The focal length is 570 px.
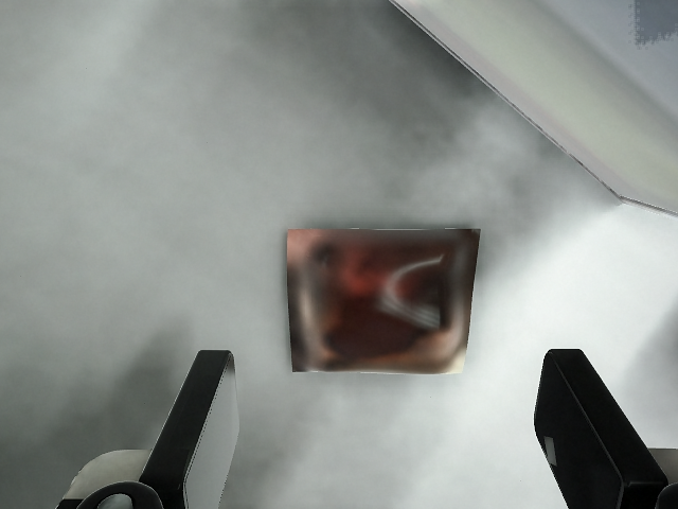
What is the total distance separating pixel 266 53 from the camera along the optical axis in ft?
0.529

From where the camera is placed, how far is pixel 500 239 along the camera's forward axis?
0.173 metres

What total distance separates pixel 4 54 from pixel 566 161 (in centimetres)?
16.4

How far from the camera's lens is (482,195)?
0.556ft

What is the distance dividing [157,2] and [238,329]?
0.098 metres

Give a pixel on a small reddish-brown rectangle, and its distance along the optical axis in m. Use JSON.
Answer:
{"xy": [415, 281], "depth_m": 0.159}

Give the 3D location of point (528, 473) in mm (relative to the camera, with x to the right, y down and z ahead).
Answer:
(64, 74, 191)

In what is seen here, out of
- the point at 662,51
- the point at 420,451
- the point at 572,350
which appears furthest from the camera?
the point at 420,451

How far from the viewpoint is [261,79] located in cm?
16.3

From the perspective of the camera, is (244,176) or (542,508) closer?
(244,176)

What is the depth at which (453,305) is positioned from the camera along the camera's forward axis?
16.4 centimetres

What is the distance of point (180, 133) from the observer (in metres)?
0.167

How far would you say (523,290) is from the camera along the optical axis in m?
0.176

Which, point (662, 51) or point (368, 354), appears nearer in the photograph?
point (662, 51)

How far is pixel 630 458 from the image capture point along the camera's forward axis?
8.8 centimetres

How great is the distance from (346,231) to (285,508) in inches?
3.99

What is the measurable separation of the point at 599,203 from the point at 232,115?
0.112 metres

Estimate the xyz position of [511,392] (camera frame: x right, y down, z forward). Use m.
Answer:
(0.056, 0.045, 0.185)
